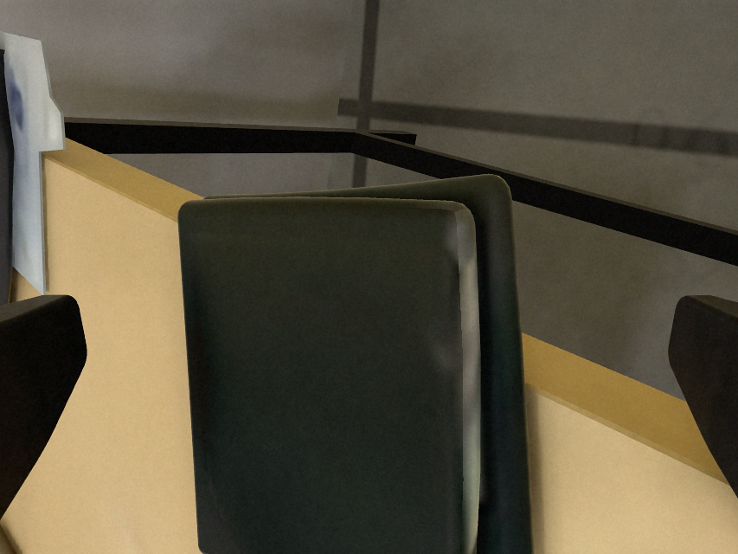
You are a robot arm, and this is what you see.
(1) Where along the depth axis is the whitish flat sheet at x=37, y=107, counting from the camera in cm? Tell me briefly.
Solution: 22.7cm, roughly.
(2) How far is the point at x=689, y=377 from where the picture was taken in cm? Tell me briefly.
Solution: About 8.3cm from the camera.
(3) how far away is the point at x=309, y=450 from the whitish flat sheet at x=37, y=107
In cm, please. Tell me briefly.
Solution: That's roughly 17.0cm.
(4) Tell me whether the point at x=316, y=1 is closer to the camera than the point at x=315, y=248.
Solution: Nope
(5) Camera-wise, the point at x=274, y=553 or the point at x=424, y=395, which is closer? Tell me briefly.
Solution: It looks like the point at x=424, y=395 is nearer.
